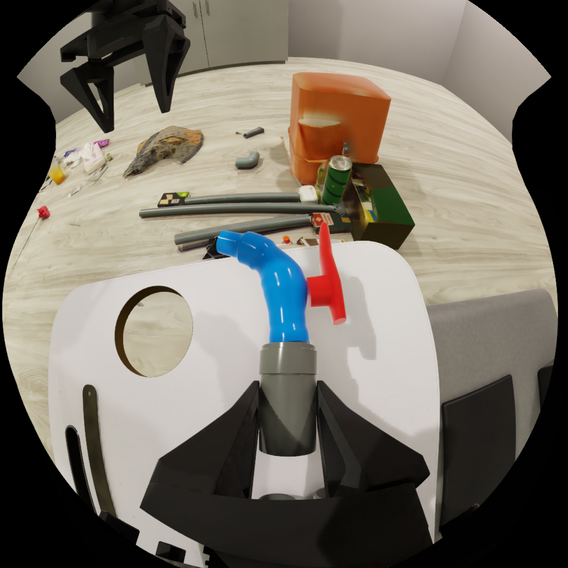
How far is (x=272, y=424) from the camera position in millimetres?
97

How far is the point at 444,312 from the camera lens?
26.2 cm

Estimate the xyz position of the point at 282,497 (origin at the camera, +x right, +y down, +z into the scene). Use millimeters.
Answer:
(-1, 162, 125)

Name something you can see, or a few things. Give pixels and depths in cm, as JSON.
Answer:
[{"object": "crumpled cloth", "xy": [171, 140], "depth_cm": 67.5}, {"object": "orange tub", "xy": [325, 126], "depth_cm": 44.8}, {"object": "dark flat blade", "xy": [90, 419], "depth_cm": 14.0}, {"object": "green drink can", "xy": [340, 162], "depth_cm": 46.4}, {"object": "blue valve", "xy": [289, 340], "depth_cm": 11.8}]

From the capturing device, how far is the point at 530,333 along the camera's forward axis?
0.236 m

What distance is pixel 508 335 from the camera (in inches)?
9.37

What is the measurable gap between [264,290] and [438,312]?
254mm

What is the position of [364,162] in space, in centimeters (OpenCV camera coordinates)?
(21.4, -32.5, 53.9)

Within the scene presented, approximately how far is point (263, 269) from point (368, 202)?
42.5cm

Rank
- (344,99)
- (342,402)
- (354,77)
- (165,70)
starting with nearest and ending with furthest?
(342,402)
(165,70)
(344,99)
(354,77)

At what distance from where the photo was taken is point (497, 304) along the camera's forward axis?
26.3 cm

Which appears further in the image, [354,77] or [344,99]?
[354,77]

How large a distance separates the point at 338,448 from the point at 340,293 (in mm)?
83

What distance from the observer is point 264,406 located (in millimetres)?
103

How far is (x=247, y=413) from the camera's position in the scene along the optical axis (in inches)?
3.14

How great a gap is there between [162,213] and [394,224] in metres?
0.589

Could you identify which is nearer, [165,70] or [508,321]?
[165,70]

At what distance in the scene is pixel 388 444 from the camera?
2.14 inches
